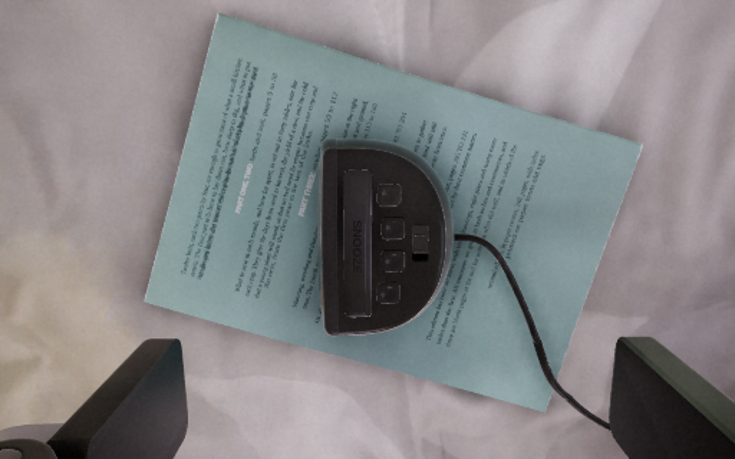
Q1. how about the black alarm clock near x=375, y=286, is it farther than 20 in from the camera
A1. no

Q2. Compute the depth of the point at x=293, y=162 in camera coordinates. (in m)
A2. ~0.292 m

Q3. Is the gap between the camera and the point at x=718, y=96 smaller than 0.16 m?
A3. no

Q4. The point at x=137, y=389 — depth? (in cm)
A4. ~8.8 cm

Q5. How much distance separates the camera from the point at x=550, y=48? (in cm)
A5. ~30.4 cm

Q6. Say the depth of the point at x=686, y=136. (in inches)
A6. ~12.6 in

